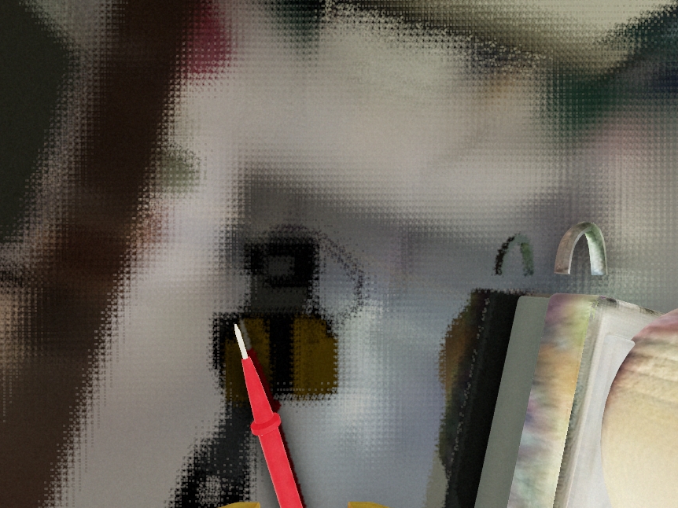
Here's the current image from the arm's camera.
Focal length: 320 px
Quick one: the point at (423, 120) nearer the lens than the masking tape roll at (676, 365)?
no

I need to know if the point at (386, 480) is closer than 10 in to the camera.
yes

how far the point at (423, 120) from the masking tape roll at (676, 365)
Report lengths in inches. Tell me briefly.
~4.4 in

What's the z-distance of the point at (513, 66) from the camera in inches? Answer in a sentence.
It's roughly 6.0 in from the lens.

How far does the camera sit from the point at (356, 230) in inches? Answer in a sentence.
Its depth is about 5.2 in.

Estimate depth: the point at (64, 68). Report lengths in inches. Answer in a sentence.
The camera is 4.4 in from the point at (64, 68).

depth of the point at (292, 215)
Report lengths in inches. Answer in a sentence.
That's 5.0 in.

